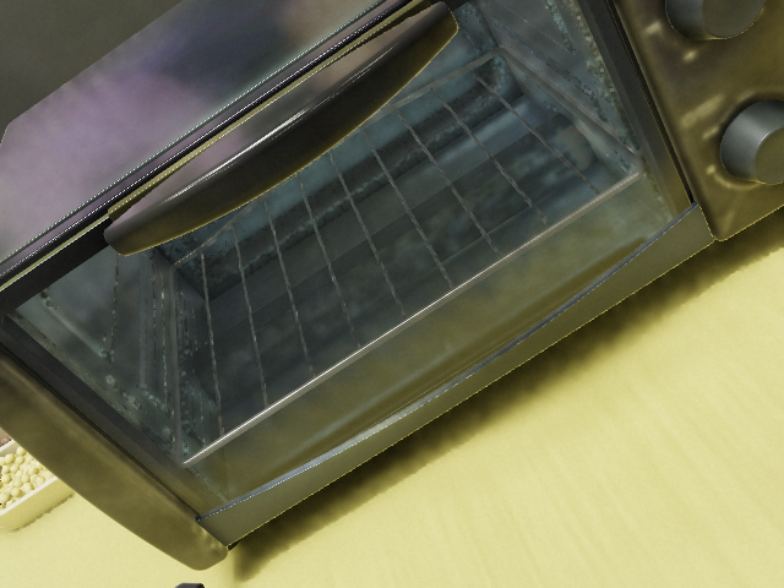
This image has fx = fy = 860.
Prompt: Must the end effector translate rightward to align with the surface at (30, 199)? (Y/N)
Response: N

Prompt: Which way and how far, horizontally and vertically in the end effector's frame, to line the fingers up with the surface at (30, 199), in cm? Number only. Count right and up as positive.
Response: (-17, -4)

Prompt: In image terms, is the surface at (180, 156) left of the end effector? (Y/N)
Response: Y

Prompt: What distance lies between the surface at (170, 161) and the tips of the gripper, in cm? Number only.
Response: 26

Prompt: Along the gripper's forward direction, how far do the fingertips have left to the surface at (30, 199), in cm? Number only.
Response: 28

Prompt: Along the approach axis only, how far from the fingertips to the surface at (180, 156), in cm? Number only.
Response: 24

